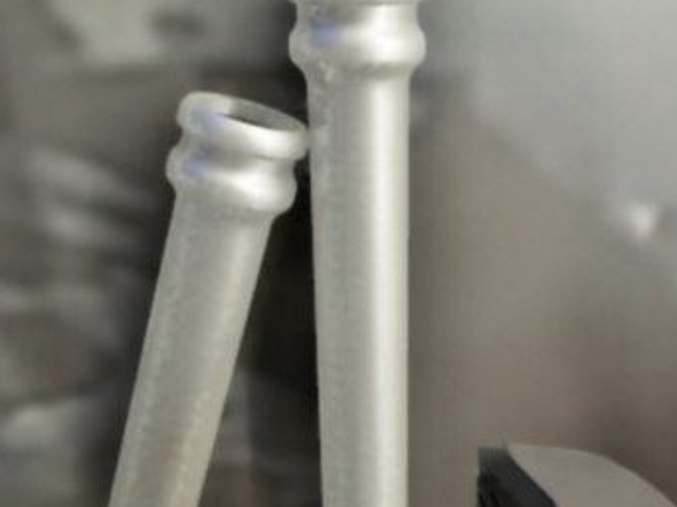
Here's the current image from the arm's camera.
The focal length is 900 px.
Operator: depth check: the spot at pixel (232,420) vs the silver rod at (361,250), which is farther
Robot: The spot at pixel (232,420).
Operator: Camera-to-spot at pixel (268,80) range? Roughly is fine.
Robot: Roughly 11 centimeters.
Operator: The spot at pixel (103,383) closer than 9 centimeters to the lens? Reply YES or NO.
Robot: NO.
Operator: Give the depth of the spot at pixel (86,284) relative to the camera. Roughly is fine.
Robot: Roughly 12 centimeters.
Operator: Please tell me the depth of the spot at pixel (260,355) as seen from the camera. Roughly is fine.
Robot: Roughly 12 centimeters.
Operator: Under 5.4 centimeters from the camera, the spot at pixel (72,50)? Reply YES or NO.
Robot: NO.
